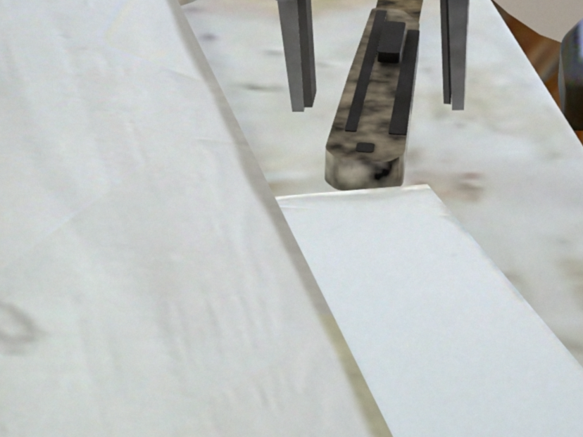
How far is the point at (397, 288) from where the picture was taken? 68.7 centimetres
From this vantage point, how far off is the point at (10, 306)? 57.5 centimetres
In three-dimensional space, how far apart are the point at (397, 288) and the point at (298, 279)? 8.4 centimetres
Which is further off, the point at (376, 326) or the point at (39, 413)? The point at (376, 326)
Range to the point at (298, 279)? 60.8 centimetres
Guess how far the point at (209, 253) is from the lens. 61.7 centimetres
